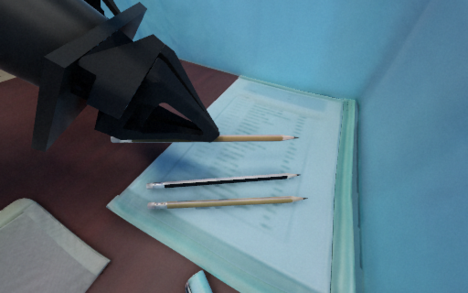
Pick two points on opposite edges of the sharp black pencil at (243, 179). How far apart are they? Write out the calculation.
True size: about 17.2 cm
Opposite edges: (146, 186), (299, 175)
Size in pixels = sqrt((299 - 146)^2 + (186 - 175)^2) = 153 px
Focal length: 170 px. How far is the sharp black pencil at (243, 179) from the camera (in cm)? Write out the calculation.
Depth = focal length * true size / size in pixels = 170 * 17.2 / 153 = 19.1 cm
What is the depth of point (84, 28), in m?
0.084
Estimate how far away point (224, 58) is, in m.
0.363
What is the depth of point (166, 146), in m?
0.225
